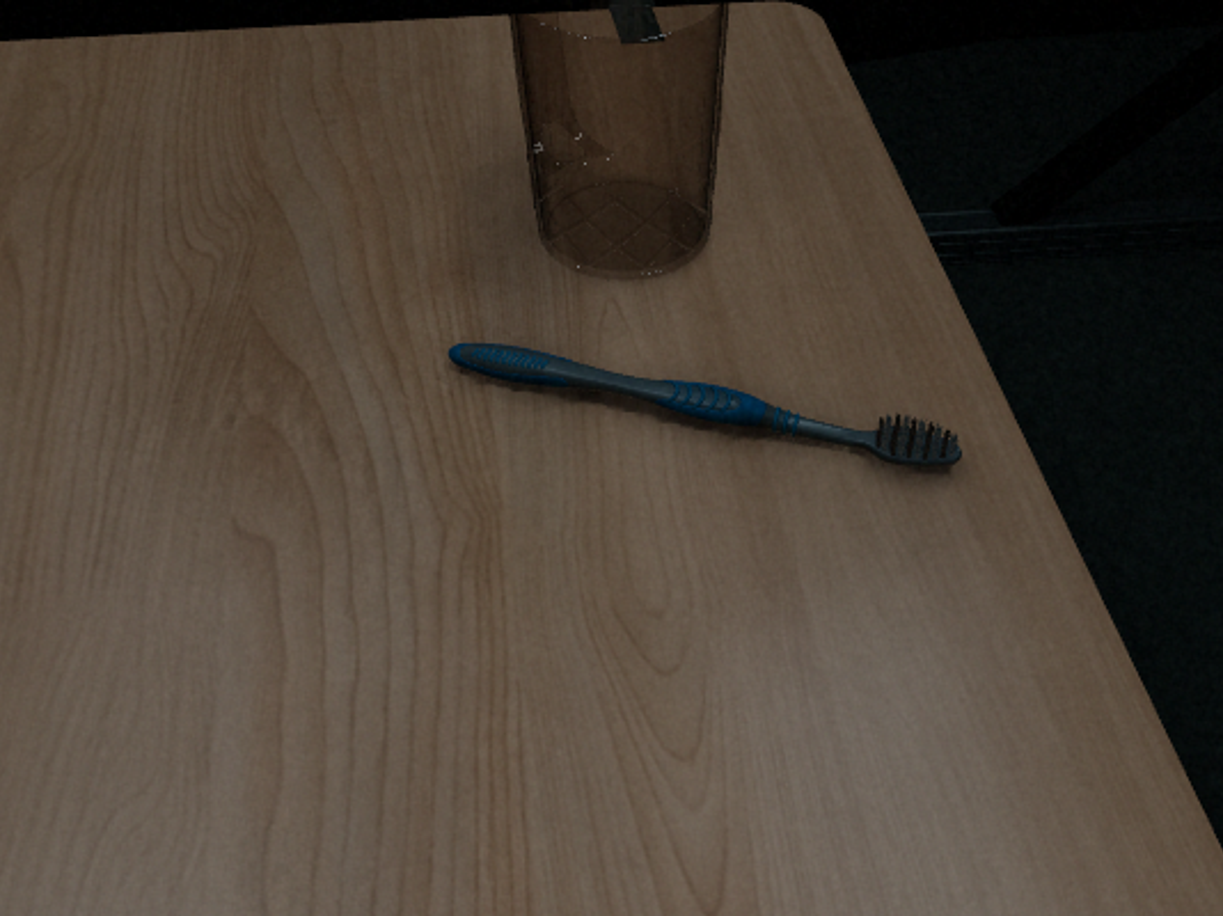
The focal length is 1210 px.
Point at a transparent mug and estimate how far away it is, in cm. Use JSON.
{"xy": [592, 184], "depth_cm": 43.8}
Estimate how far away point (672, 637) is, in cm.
36.6
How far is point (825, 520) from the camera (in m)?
0.40
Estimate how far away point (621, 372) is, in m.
0.44
